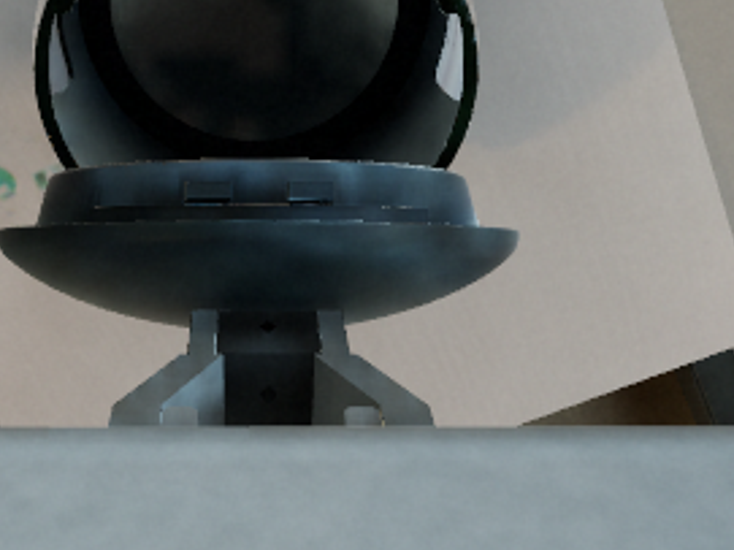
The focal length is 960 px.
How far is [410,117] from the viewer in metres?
0.399

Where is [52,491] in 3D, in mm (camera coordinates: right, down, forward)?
(-41, 28, 123)

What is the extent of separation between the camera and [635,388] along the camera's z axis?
149.5 centimetres

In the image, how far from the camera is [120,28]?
39.8cm

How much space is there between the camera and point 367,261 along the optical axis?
170 millimetres

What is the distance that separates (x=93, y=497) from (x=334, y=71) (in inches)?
12.64

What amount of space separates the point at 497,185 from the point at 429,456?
368 millimetres

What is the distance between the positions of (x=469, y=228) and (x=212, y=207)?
0.048 metres

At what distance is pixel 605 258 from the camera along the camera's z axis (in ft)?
1.700

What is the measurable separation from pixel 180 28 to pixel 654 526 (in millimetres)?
329

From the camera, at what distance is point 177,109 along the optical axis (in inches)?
16.49

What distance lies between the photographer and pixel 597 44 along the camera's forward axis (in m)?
0.461

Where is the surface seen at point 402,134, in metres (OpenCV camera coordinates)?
(0.013, -0.059, 0.395)

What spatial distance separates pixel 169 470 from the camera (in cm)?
12.8
